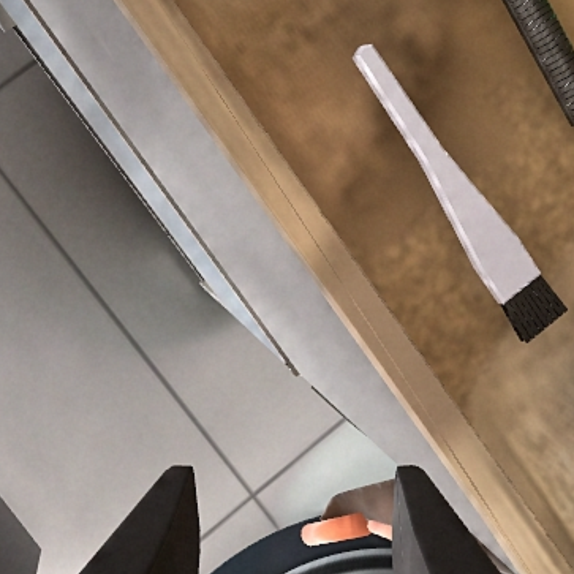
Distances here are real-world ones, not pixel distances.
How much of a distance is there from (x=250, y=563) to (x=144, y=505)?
3.494ft

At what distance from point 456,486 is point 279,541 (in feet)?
3.12

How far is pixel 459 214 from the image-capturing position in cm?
17.7

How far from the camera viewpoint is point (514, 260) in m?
0.18

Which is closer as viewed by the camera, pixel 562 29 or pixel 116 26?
pixel 562 29

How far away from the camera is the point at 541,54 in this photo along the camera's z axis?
17.8 centimetres

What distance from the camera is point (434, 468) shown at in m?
0.22

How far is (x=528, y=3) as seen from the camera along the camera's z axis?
17.4 cm

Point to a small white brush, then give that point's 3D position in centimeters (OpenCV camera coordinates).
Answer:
[506, 280], at (4.8, -0.1, 18.0)

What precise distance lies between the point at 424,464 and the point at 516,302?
7.0 cm

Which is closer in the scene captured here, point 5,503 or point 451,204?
point 451,204

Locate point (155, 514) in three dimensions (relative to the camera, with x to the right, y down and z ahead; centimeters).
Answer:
(-1.4, 2.5, 9.1)

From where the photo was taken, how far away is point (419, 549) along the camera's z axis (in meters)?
0.08

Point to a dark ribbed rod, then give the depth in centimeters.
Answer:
(535, 18), 17.5 centimeters

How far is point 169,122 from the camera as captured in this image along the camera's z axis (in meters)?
0.24

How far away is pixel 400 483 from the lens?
0.324 feet

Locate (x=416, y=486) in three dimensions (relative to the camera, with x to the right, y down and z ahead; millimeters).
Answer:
(15, 23, 97)

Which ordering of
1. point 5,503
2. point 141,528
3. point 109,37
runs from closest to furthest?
point 141,528 → point 109,37 → point 5,503

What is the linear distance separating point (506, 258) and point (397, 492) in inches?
3.54
